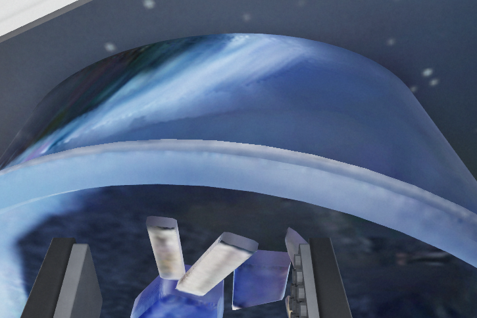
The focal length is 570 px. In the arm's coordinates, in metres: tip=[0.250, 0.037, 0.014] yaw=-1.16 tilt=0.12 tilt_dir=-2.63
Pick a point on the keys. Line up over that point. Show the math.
Keys: pixel (156, 317)
Where the gripper would land: (196, 186)
Error right in the image ~ -0.013 m
Error up in the image ~ -0.041 m
Image right, in the arm's axes = (cos(yaw), sin(yaw)) = (cos(-1.16), sin(-1.16)) = (0.399, -0.917)
Image up, in the arm's axes = (-sin(yaw), cos(yaw)) = (0.917, 0.399)
Move = error right * image right + error up * image up = -0.013 * (0.399, -0.917) + (-0.041) * (0.917, 0.399) = (-0.043, -0.004) m
New position = tip + move = (0.250, 0.037) + (-0.043, -0.004) = (0.207, 0.033) m
Length of the move = sqrt((-0.043)**2 + (-0.004)**2) = 0.043 m
Lined up to begin with (within 0.02 m)? 0.043 >= 0.02, so no
